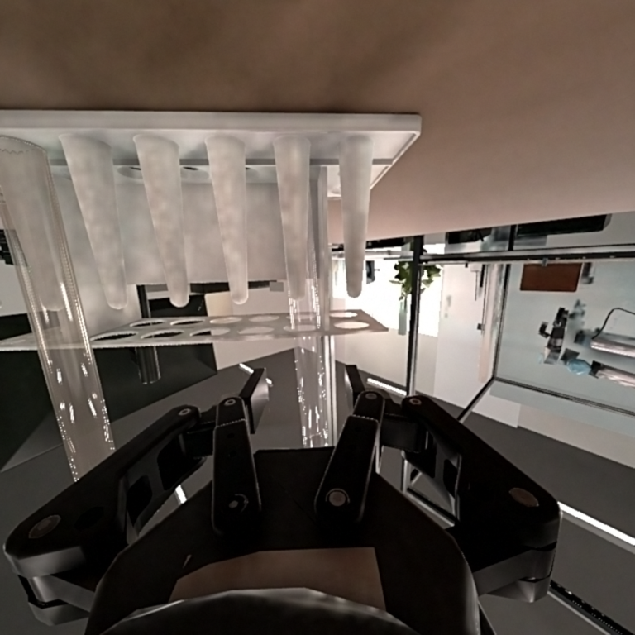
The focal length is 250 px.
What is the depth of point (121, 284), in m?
0.112
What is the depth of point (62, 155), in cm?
11.1
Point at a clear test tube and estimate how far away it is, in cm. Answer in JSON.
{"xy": [305, 358], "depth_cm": 15.3}
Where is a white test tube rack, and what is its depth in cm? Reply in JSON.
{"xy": [119, 159], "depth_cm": 11.6}
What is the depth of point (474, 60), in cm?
7.1
